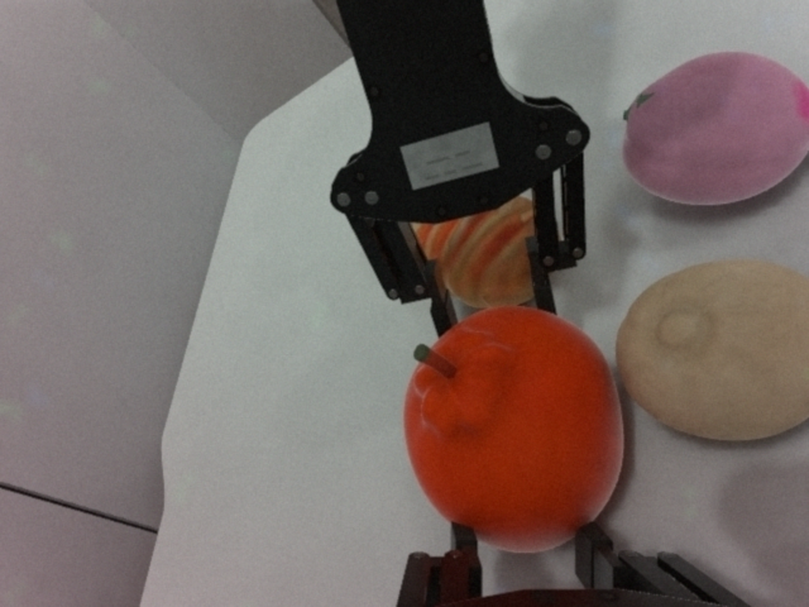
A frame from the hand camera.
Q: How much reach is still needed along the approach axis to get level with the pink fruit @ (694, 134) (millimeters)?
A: 20
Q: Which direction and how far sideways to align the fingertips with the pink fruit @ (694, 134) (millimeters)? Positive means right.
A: 68
